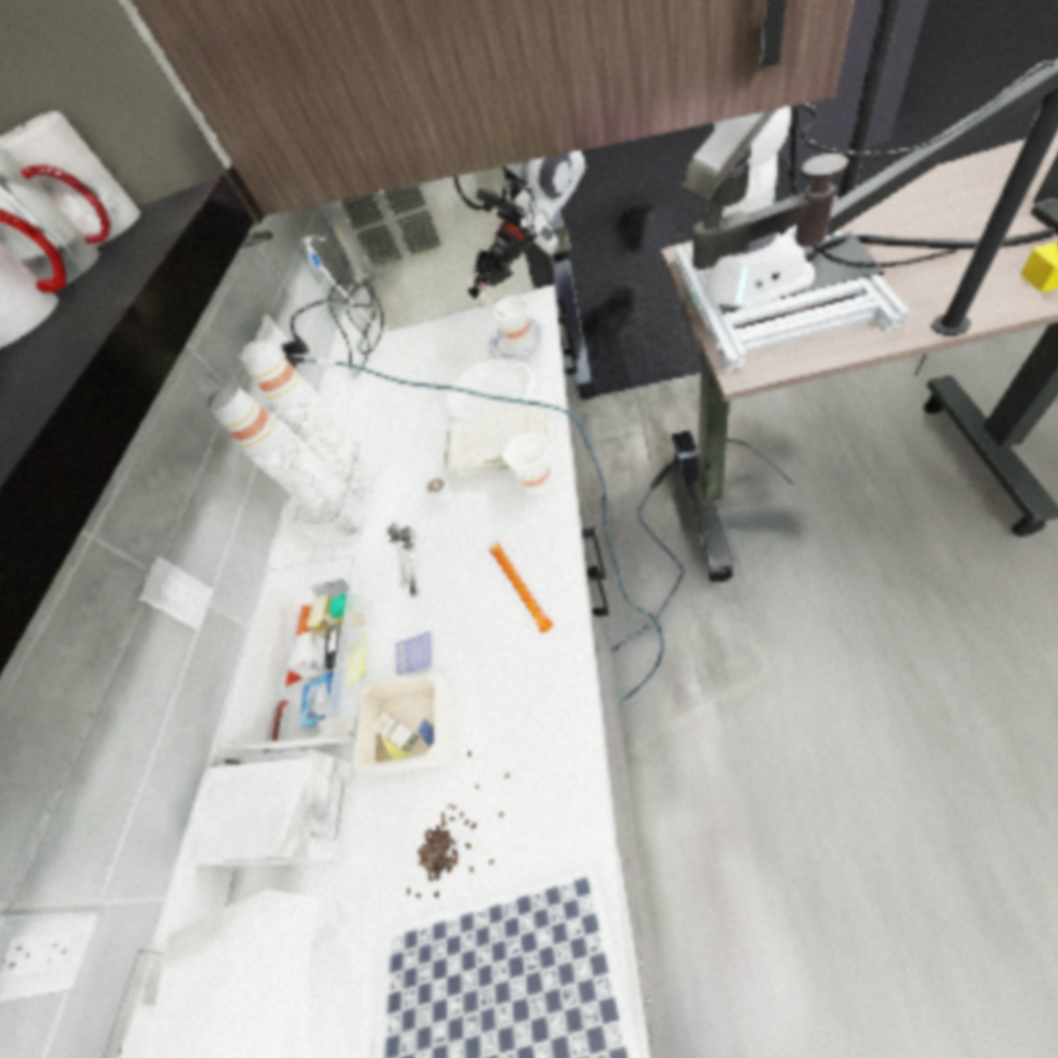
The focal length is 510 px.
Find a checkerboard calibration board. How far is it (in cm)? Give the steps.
Pixel: (538, 977)
Edges: (376, 1040), (621, 974)
Size in pixels = √((621 − 376)² + (1040 − 974)²) = 254 px
Physical size ≈ 30.5 cm
Depth = focal length × physical size / size in pixels = 510 × 30.5 / 254 = 61.2 cm
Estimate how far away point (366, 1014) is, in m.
0.656
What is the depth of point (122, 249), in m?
0.514
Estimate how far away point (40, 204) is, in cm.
47.0
